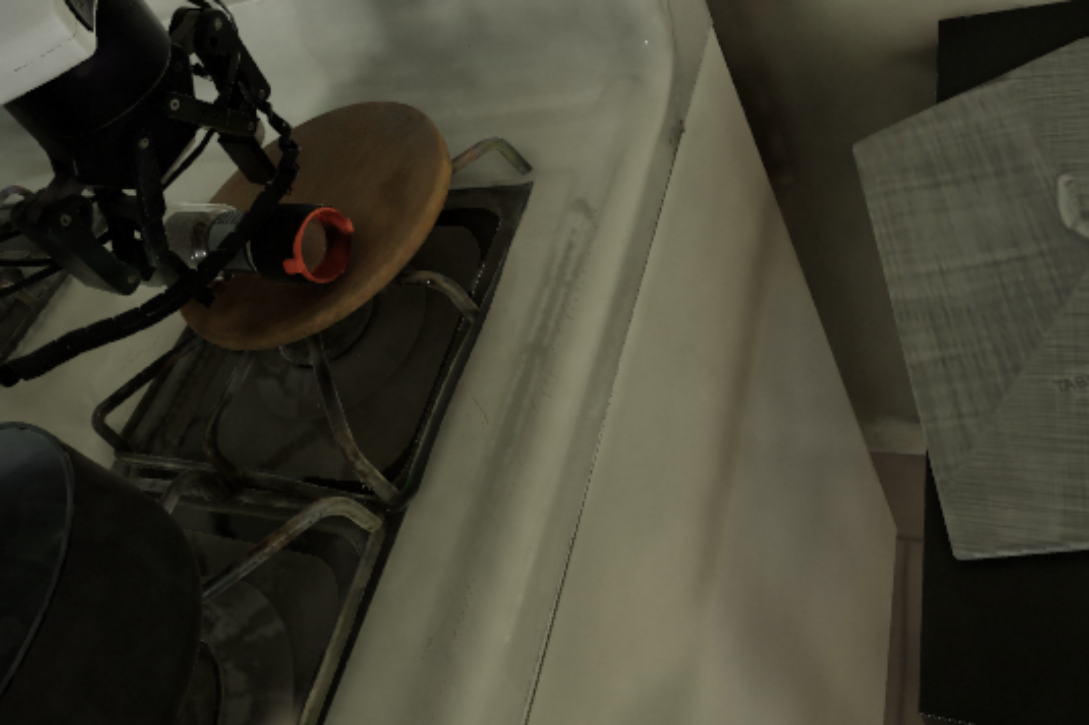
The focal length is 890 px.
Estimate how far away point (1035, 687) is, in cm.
40.7
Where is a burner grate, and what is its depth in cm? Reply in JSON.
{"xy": [353, 453], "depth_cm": 40.0}
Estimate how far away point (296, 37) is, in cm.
61.2
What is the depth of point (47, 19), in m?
0.292
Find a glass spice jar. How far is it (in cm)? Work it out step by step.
Location: (316, 253)
Edges: (287, 203), (287, 283)
Size in pixels = 283 - 203 = 80 px
Physical size ~ 4.0 cm
Depth = focal length * physical size / size in pixels = 890 * 4.0 / 80 = 44.5 cm
